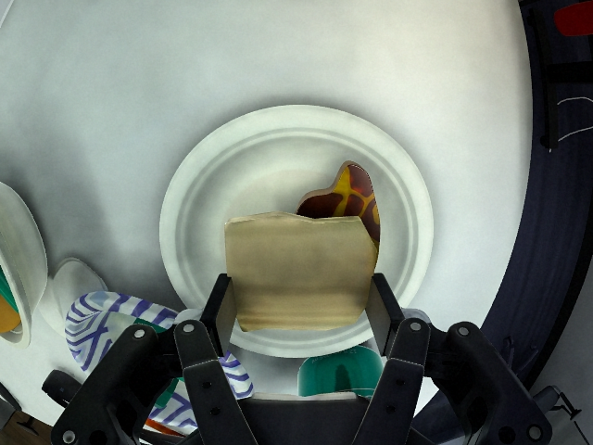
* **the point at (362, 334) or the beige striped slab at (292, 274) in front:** The beige striped slab at (292, 274)
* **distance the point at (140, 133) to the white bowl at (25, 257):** 12cm
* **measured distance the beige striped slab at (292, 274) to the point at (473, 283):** 14cm
